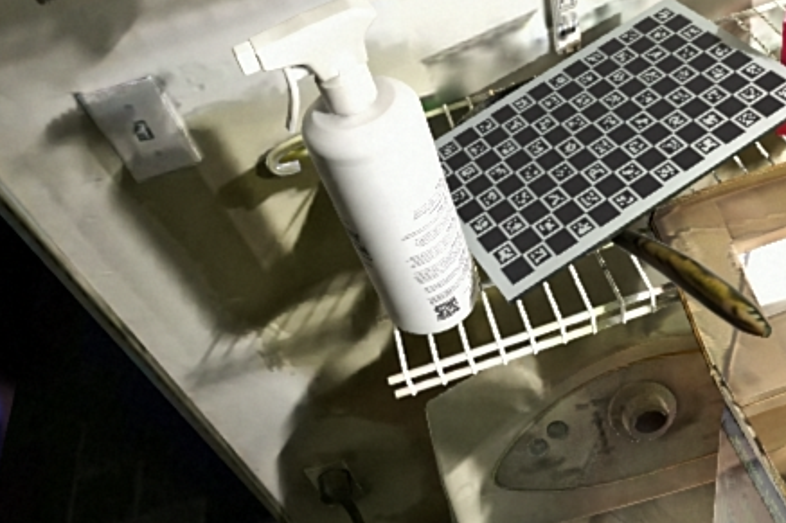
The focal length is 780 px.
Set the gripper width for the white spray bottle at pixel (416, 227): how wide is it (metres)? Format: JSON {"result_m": 0.076}
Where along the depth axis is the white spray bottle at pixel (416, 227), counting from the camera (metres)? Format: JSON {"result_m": 0.538}
